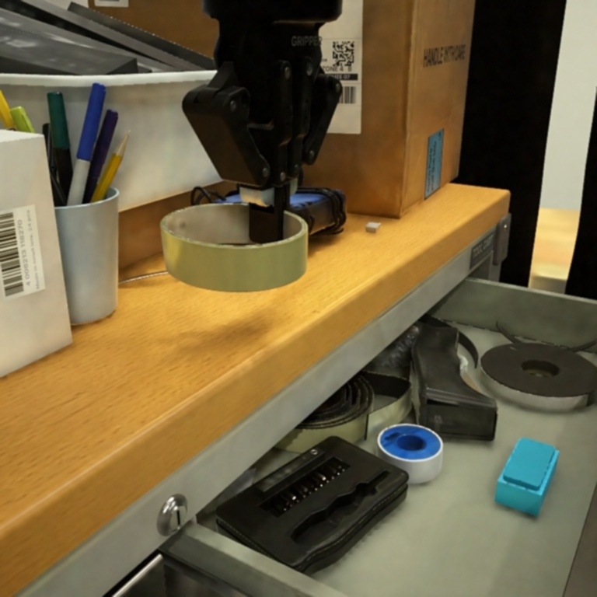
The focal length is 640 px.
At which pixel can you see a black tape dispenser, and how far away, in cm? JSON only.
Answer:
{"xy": [452, 399], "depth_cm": 55.1}

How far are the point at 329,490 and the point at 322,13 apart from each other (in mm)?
315

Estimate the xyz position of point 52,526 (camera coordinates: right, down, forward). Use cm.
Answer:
(-10.1, 9.4, 26.2)

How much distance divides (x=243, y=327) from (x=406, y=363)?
1.040 ft

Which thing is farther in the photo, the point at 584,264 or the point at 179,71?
the point at 584,264

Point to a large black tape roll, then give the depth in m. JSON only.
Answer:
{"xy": [577, 391], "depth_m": 0.604}

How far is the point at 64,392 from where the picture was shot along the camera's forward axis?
33.5cm

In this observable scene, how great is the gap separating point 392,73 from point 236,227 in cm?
29.8

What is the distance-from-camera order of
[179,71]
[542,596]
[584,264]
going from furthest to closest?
[584,264] → [179,71] → [542,596]

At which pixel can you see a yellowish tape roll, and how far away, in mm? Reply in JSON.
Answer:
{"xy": [208, 261], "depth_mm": 326}

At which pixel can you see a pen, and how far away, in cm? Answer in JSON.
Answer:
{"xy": [80, 175], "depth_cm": 40.0}

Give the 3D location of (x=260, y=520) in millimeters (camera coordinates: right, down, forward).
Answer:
(-26, 151, 434)

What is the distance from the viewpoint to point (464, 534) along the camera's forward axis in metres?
0.453

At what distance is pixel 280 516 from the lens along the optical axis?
437 mm

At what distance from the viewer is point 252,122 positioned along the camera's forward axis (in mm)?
354

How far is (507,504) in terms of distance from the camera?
480 mm

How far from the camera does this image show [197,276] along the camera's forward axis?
33.2 cm

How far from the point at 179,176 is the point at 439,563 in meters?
0.346

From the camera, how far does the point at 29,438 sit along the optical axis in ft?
0.972

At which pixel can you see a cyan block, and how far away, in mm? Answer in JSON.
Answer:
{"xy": [519, 483], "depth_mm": 472}

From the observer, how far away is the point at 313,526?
0.443 metres

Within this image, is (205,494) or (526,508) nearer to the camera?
(205,494)
